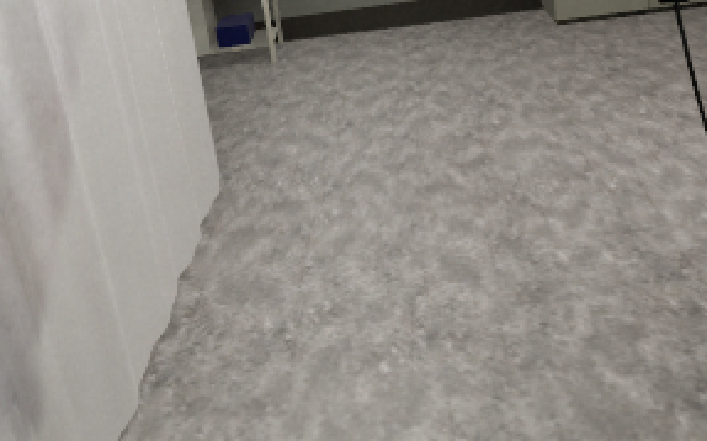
I need to know if point x=656, y=390 is closer than 330 cm to the camera.

Yes.

I need to know if point x=614, y=392 is closer than 400 cm to the camera.

Yes.

I need to know if point x=668, y=358 is closer than 100 cm to the camera.

No.

I need to know if point x=567, y=390 is closer than 400 cm to the camera.

Yes.

I need to know if point x=651, y=415 is closer than 300 cm to the camera.

Yes.

Point x=614, y=392 is how far from point x=651, y=415 (cm)? Just the number.

10

